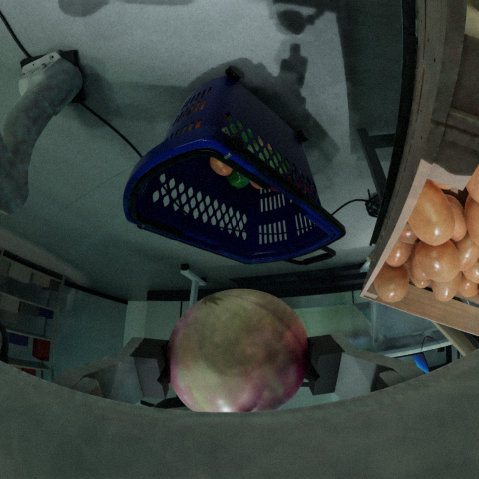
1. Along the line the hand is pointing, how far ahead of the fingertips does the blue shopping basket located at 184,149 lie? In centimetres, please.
22.6 cm in the pointing direction.
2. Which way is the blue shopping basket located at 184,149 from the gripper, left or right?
Left, no doubt.
